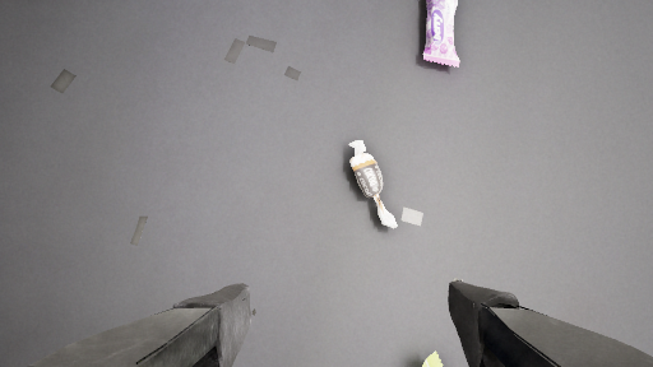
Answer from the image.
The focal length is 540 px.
viewer distance to pixel (381,101) (cm)	36.7
distance camera to pixel (309,196) (cm)	33.7
pixel (139,273) depth from viewpoint (cm)	30.2
